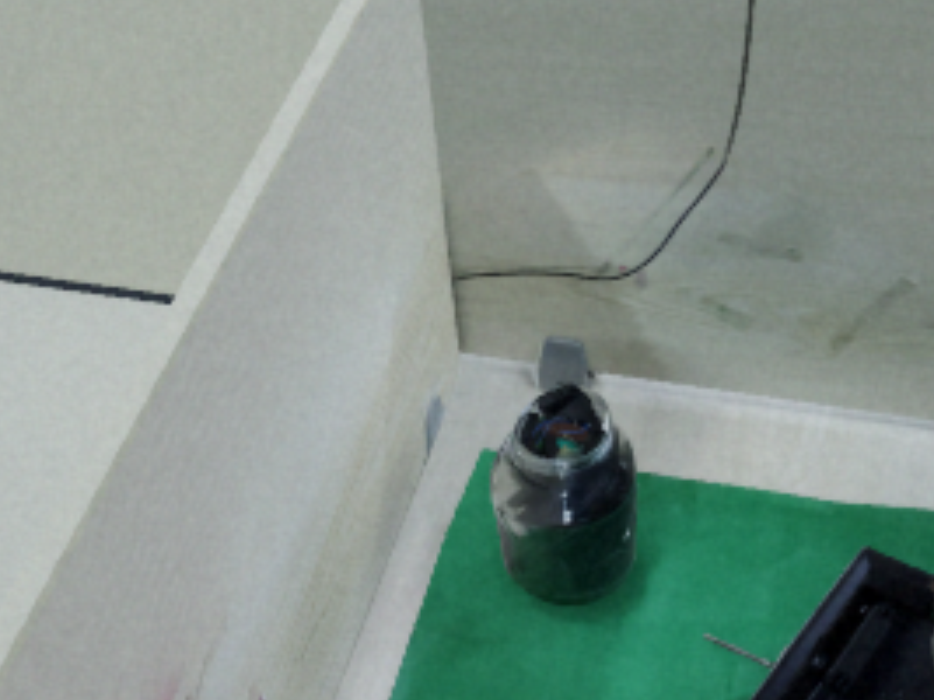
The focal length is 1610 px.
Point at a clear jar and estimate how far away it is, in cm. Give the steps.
Location: (568, 537)
Edge pixels: (489, 495), (635, 495)
Apparent size = 635 − 489 = 146 px
Actual size ≈ 10.8 cm
Distance = focal length × actual size / apparent size = 1610 × 10.8 / 146 = 119.1 cm
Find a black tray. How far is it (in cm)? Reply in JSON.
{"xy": [872, 659], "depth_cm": 116.3}
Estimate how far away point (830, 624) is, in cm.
116.5
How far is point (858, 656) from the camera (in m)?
1.166
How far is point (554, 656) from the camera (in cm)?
123.3
